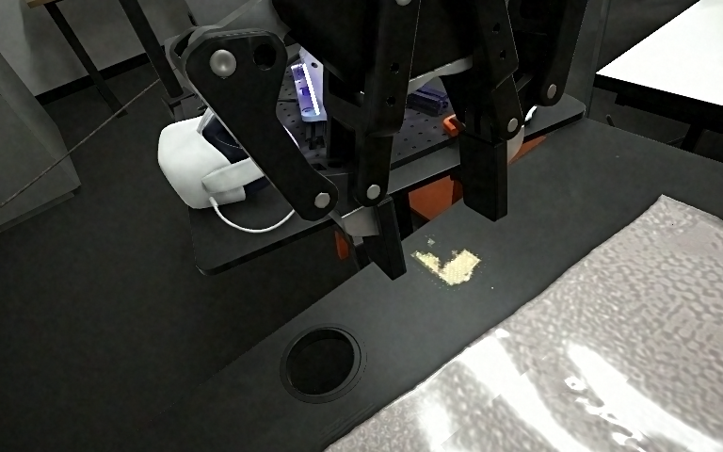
**Question:** If you measured straight from the point at <638, 390> to the point at <2, 401> with a ruler, what would you get? (in centimeters) A rough figure will do.
**Answer:** Somewhere around 174 cm.

**Question:** Measure the straight-line distance from the point at <441, 12> to the point at <98, 295>. (in centimeters) A rough figure will do.
**Answer:** I get 182 cm.

**Question:** camera-to-point at <2, 401> minus camera-to-point at <498, 225>? (in centimeters) A rough figure will do.
**Answer:** Around 82 cm deeper.

